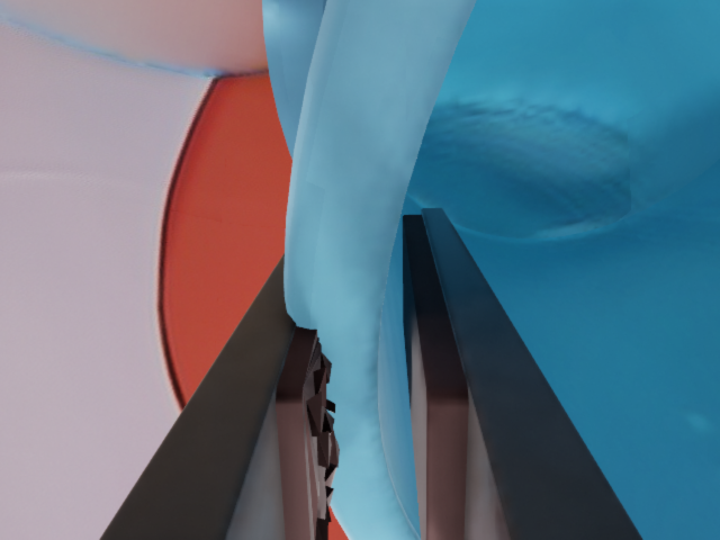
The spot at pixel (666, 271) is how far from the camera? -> 20.2 centimetres
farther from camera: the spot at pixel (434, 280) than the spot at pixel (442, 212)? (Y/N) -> N
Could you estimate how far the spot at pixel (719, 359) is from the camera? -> 17.6 centimetres
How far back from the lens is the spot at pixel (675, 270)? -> 20.1 centimetres
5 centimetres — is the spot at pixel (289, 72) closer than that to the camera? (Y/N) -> N
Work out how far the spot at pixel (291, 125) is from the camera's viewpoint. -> 13.3 centimetres
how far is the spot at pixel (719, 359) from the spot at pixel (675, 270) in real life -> 3.6 centimetres
